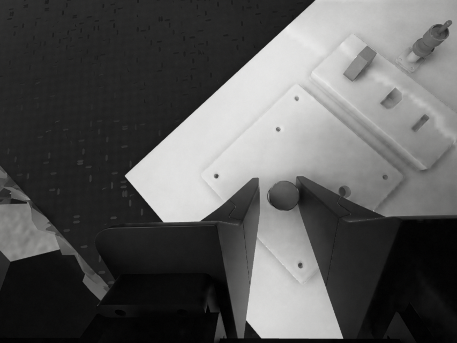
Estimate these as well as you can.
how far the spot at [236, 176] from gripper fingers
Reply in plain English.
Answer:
The distance from the fingertips to the spot at [236, 176] is 4.0 centimeters.
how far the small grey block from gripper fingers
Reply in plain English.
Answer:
The distance from the fingertips to the small grey block is 11.6 centimeters.
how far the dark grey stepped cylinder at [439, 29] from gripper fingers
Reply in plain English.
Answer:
The distance from the fingertips to the dark grey stepped cylinder at [439, 29] is 15.9 centimeters.
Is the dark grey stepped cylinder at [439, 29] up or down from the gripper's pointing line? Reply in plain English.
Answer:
For pointing at the dark grey stepped cylinder at [439, 29], the required vertical shift in the gripper's own frame is up.
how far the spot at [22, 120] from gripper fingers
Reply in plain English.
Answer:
The distance from the fingertips to the spot at [22, 120] is 25.2 centimeters.
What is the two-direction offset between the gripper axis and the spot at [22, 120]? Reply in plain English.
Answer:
The in-plane displacement from the gripper axis to the spot at [22, 120] amounts to 24.0 centimeters to the left and 2.6 centimeters up.
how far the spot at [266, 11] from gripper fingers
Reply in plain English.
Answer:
The distance from the fingertips to the spot at [266, 11] is 17.7 centimeters.
